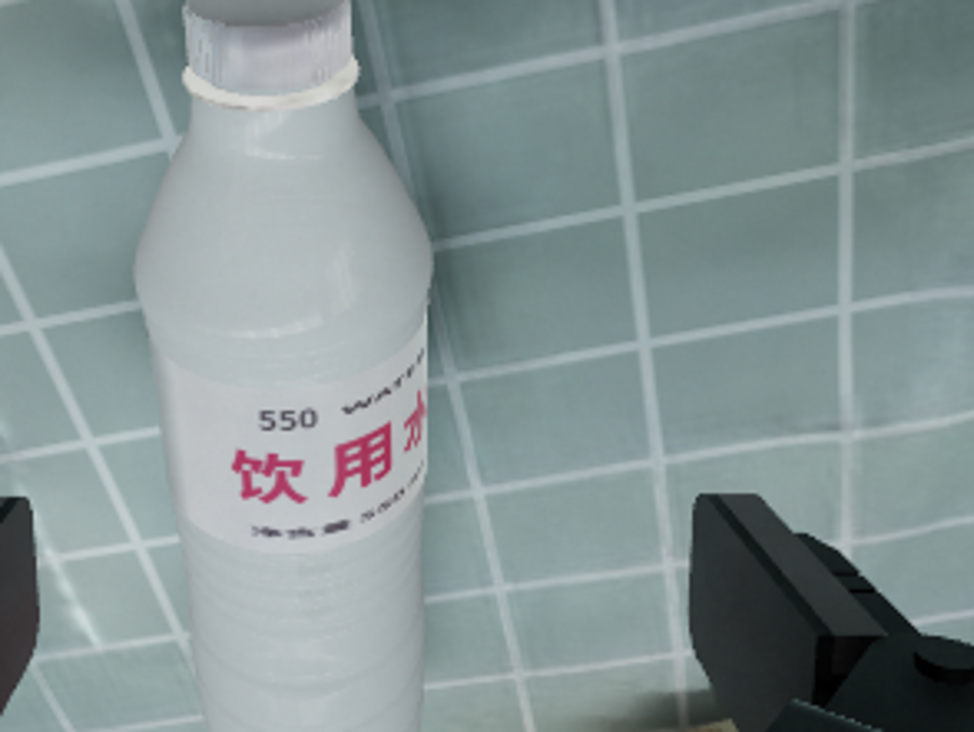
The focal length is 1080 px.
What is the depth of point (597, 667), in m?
0.331
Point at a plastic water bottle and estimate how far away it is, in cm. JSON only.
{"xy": [296, 200], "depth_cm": 19.1}
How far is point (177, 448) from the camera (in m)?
0.223
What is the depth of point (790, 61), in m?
0.230
